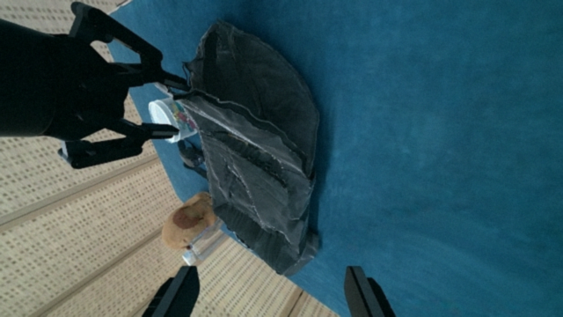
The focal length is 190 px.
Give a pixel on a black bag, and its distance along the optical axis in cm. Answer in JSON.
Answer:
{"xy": [262, 78], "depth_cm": 24.8}

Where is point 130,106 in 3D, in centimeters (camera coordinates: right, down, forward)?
(-79.5, -27.6, 99.1)

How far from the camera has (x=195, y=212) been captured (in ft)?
1.860

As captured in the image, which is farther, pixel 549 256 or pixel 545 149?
pixel 549 256

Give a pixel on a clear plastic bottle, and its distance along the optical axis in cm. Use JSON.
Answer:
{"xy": [202, 244], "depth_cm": 47.6}

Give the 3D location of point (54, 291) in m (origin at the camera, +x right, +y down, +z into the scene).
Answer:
(-1.045, 0.610, 0.867)

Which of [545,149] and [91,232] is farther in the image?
[91,232]

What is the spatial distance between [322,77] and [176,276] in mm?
237

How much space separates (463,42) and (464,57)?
1.2 centimetres

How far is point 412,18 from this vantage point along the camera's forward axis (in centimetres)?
16.5

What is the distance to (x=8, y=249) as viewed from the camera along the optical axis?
0.765 m

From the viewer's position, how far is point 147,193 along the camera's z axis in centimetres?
112.3

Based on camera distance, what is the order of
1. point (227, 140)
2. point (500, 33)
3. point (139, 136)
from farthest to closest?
point (227, 140) > point (139, 136) > point (500, 33)

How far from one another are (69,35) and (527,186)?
39.9 cm

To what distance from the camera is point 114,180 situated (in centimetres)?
100.3

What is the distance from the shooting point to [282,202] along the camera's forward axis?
30.0 cm

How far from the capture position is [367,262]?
1.097 ft

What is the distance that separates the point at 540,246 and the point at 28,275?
153.3cm

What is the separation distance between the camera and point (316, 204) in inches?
13.64
